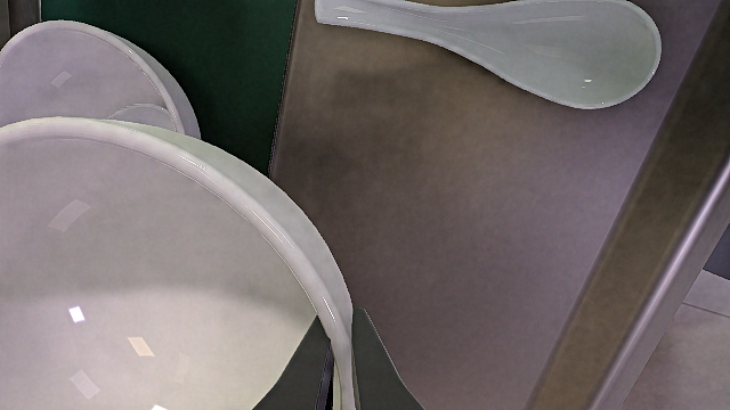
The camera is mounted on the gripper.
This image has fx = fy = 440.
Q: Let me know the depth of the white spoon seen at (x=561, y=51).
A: about 170 millimetres
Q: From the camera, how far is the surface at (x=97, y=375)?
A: about 145 millimetres
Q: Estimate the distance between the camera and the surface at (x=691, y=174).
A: about 169 millimetres
